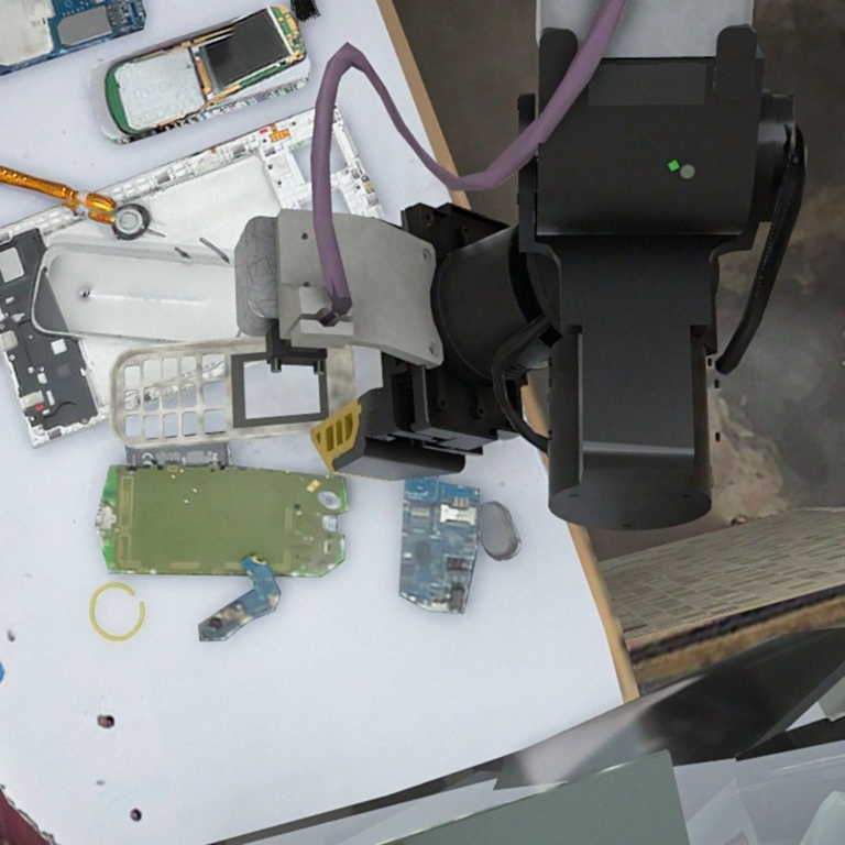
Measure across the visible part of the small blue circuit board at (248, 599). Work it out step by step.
Physical size: about 4.2 cm
Edge pixels: (220, 641), (269, 570)
Size in the image = sqrt((269 - 220)^2 + (641 - 570)^2) = 86 px
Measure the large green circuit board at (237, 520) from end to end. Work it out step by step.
Physical size: about 12.1 cm
Edge pixels: (96, 518), (337, 522)
Size in the image = sqrt((337 - 96)^2 + (522 - 518)^2) = 241 px
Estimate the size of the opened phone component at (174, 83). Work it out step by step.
Physical size: about 11.9 cm
Edge pixels: (94, 110), (303, 41)
Size in the image = sqrt((303 - 94)^2 + (110 - 41)^2) = 220 px
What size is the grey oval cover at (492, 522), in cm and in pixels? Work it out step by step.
Physical size: about 3.1 cm
Edge pixels: (484, 502), (509, 559)
Size in the image = sqrt((509 - 484)^2 + (559 - 502)^2) = 62 px
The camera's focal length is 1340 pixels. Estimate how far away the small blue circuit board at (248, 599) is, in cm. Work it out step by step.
Distance from the camera = focal length * physical size / size in the image = 1340 * 4.2 / 86 = 65.4 cm
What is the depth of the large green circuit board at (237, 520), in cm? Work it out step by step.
Distance from the camera = focal length * physical size / size in the image = 1340 * 12.1 / 241 = 67.3 cm
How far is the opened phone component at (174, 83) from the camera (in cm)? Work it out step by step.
Distance from the camera = focal length * physical size / size in the image = 1340 * 11.9 / 220 = 72.5 cm
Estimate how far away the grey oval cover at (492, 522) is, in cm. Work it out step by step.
Distance from the camera = focal length * physical size / size in the image = 1340 * 3.1 / 62 = 67.0 cm
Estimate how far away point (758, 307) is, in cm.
44.1
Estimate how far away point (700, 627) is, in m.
0.66
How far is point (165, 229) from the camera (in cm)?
70.9
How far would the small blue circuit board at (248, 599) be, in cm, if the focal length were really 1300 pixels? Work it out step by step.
Distance from the camera = focal length * physical size / size in the image = 1300 * 4.2 / 86 = 63.5 cm
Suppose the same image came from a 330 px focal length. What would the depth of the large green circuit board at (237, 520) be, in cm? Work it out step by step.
Distance from the camera = focal length * physical size / size in the image = 330 * 12.1 / 241 = 16.6 cm
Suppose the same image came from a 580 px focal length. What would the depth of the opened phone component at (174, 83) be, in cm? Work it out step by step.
Distance from the camera = focal length * physical size / size in the image = 580 * 11.9 / 220 = 31.4 cm
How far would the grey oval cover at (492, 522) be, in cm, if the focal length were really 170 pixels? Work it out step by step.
Distance from the camera = focal length * physical size / size in the image = 170 * 3.1 / 62 = 8.5 cm
